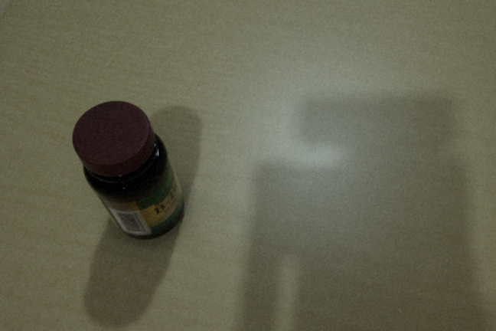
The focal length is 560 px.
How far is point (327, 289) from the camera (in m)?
0.35
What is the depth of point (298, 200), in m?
0.38
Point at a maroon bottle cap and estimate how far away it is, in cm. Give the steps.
Pixel: (105, 128)
Edges: (78, 156), (149, 121)
Size in pixels = √((149 − 78)² + (156 − 121)²) = 79 px
True size ≈ 3.9 cm
Distance from the camera = focal length × true size ÷ size in pixels = 560 × 3.9 ÷ 79 = 27.6 cm
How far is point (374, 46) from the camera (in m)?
0.44
